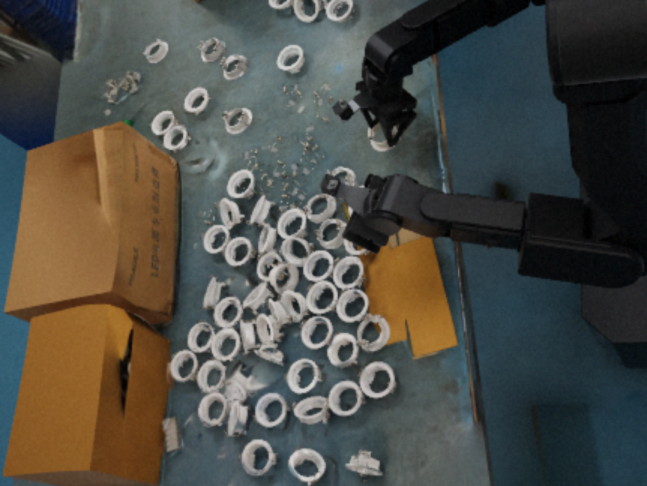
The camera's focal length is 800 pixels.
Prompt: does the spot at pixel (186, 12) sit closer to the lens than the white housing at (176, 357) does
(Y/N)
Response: N

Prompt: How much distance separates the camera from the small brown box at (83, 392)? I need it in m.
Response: around 1.39 m

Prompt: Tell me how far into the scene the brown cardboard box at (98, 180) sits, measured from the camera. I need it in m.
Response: around 1.57 m

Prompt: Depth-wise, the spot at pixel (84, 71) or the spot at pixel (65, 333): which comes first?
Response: the spot at pixel (65, 333)

